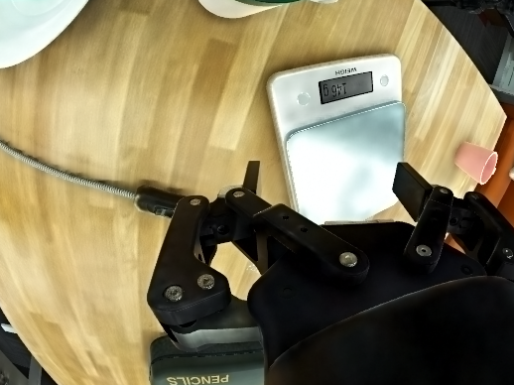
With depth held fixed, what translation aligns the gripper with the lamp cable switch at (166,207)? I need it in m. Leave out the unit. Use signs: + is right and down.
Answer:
[-0.134, 0.049]
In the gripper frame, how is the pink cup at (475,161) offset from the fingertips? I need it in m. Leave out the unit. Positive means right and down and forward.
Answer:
[0.292, 0.064, 0.155]
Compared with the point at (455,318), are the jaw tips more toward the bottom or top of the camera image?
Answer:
top
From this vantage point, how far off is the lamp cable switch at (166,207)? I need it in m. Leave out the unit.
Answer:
0.206
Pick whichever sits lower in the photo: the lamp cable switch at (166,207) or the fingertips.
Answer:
the lamp cable switch at (166,207)
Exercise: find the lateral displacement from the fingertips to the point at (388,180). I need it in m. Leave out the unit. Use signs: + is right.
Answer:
0.102
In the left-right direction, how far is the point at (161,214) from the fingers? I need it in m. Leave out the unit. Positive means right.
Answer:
-0.140
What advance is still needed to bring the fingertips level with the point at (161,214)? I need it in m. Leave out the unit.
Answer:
0.021
